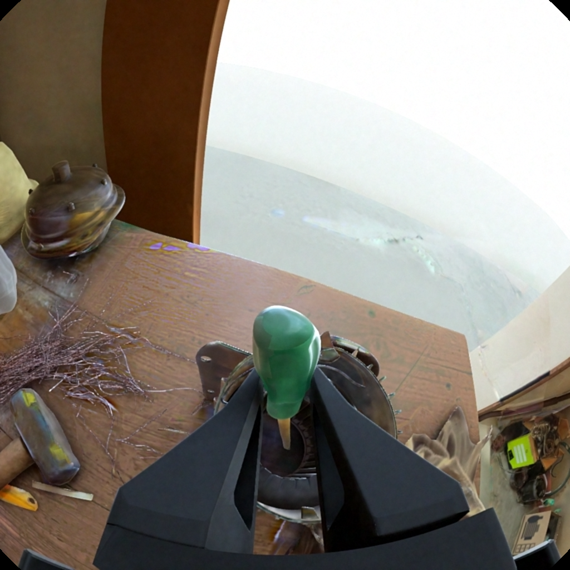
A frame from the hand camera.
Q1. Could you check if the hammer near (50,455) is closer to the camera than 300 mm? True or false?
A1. true

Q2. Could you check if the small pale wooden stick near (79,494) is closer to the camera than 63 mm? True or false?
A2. false

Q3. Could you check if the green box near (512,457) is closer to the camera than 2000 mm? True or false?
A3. true

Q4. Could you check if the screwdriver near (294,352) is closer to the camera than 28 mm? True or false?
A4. false

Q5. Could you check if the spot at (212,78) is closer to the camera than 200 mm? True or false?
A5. false

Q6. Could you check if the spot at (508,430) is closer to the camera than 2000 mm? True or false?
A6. true

